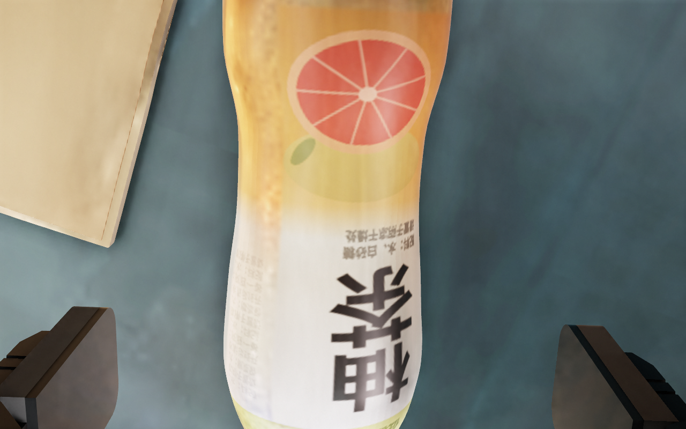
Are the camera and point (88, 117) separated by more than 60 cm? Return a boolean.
false

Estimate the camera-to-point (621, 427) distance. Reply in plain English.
Point (621, 427) sits about 11.2 cm away.

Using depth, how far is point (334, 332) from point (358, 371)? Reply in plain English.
They're about 1.5 cm apart.

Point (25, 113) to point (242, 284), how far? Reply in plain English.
Best guess: 10.0 cm.

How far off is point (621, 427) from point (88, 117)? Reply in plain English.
That's roughly 20.6 cm.

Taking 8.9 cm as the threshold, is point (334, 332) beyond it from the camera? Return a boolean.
true

